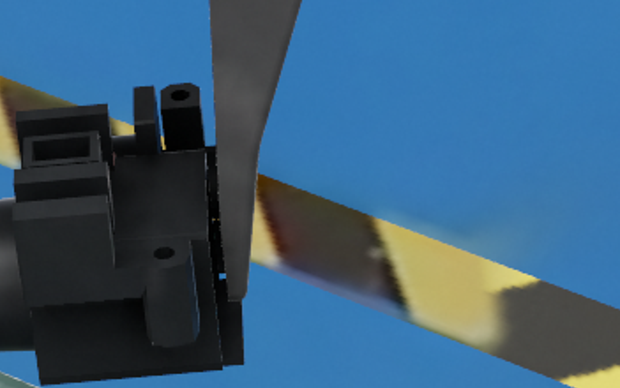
Q: Judge whether the point at (128, 297) lies more than 200 cm away from the camera. (yes/no)
A: No.
Q: Let me know the depth of the point at (239, 69).
A: 87.1 cm.
Q: What's the z-distance of the point at (73, 318) from the camera?
A: 89.3 cm.
Q: Can you tell how far the point at (205, 221) is from the camera?
A: 88.7 cm.
Q: In this picture, how far from the camera is the point at (29, 117)?
A: 89.9 cm.
